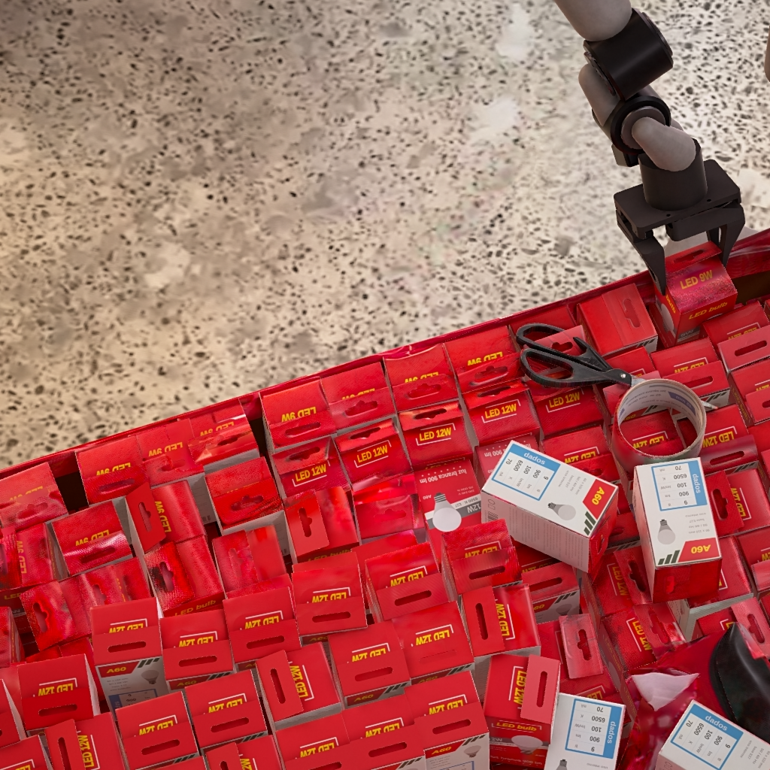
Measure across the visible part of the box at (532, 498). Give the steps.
Real size ≈ 11.7 cm
Endpoints: (488, 478), (610, 533)
Apparent size = sqrt((610 - 488)^2 + (533 - 478)^2) = 134 px
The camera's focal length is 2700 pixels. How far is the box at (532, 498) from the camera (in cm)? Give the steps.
Distance = focal length * real size / apparent size = 2700 * 11.7 / 134 = 235.7 cm
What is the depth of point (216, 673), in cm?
226.4
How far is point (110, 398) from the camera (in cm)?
359.6
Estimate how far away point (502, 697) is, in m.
2.242
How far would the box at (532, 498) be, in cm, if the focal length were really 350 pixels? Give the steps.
Distance = focal length * real size / apparent size = 350 * 11.7 / 134 = 30.6 cm
